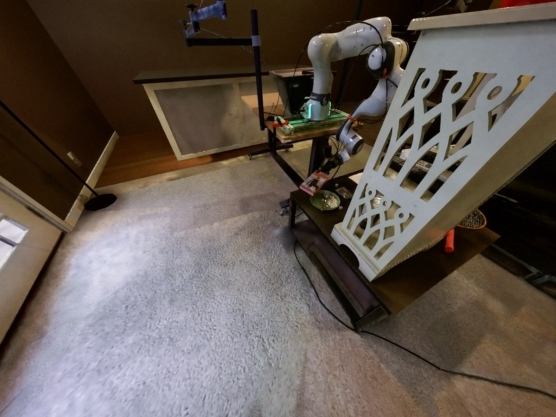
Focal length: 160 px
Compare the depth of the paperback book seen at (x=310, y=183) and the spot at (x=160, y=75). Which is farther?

Looks like the spot at (x=160, y=75).

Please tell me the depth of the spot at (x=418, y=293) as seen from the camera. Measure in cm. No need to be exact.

Looks like 65 cm.

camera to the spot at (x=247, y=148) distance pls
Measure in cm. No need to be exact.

It's roughly 250 cm from the lens.

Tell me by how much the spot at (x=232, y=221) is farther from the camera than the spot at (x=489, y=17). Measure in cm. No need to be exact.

It's 119 cm deeper.

